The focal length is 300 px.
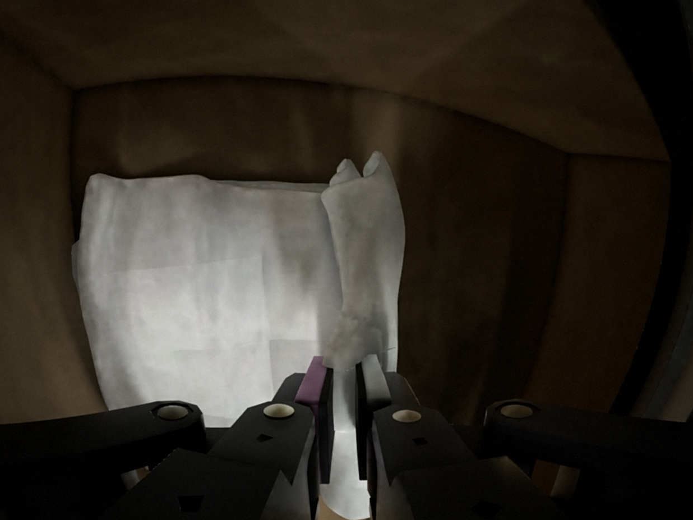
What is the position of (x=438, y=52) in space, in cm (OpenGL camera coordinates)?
(3.6, 8.3, -9.6)

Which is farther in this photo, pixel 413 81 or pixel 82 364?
pixel 413 81

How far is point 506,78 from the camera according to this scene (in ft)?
0.362

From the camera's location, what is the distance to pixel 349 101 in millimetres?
152

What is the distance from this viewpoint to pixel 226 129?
0.423ft

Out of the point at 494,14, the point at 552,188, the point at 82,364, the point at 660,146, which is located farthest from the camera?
the point at 552,188

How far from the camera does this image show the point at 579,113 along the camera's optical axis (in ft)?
0.423

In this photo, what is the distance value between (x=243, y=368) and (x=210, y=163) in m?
0.100

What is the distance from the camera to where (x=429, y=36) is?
3.29 inches

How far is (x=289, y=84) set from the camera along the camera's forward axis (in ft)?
0.445

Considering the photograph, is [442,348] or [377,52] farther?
[442,348]

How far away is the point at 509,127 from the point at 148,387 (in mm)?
307

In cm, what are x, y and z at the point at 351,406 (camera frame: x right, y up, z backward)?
(0.1, -3.9, -7.4)

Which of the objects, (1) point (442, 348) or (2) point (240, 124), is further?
(1) point (442, 348)

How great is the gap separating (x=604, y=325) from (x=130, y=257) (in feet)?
1.347

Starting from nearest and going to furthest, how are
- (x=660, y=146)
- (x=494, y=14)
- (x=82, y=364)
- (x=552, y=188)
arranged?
(x=494, y=14)
(x=82, y=364)
(x=660, y=146)
(x=552, y=188)

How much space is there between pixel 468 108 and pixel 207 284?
18.9cm

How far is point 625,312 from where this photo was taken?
8.60 inches

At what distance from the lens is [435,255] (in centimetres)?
20.4

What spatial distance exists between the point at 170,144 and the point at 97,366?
0.365 ft

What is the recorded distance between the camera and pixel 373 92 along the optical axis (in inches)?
6.15

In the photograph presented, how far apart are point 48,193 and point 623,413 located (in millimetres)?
745

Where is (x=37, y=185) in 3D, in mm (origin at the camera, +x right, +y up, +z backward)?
(-119, 28, -69)
